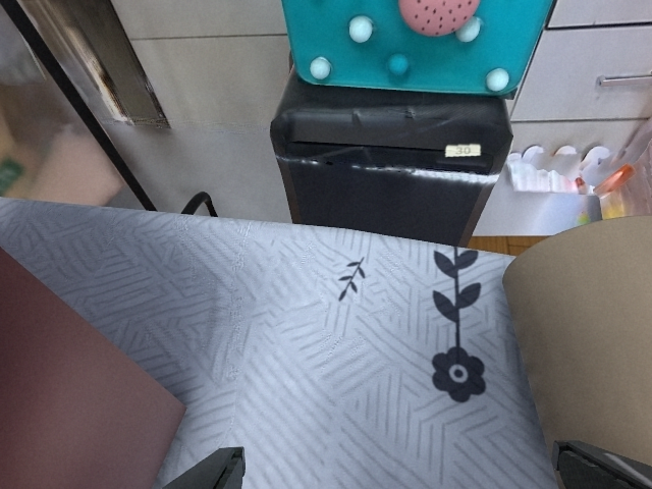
| depth gap the point at 120,74 vs the point at 594,356 | 69.5cm |
| d(the point at 594,356, the point at 263,161) | 91.3cm |
| distance the point at 50,239 to the point at 120,74 | 71.0cm |
| the point at 50,239 range from camera | 25.8cm |
| the point at 379,357 z-depth | 20.7cm |
| foreground pick, the point at 263,161 vs the point at 381,88 | the point at 381,88 |
| range to the point at 479,268 | 23.2cm |
| true distance the point at 479,268 to the point at 379,357 | 7.7cm |
